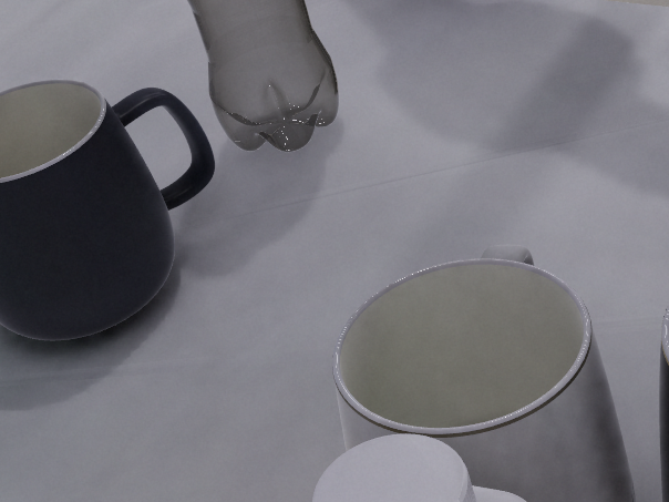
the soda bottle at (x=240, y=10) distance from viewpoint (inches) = 26.7
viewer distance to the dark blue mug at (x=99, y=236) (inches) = 24.2
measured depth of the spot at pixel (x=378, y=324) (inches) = 18.8
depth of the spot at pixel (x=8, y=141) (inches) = 26.4
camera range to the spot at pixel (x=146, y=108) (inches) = 25.7
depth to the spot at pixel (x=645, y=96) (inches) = 27.4
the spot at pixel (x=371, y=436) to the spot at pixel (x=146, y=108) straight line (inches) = 10.6
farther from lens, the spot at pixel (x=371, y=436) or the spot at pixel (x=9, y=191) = spot at pixel (x=9, y=191)
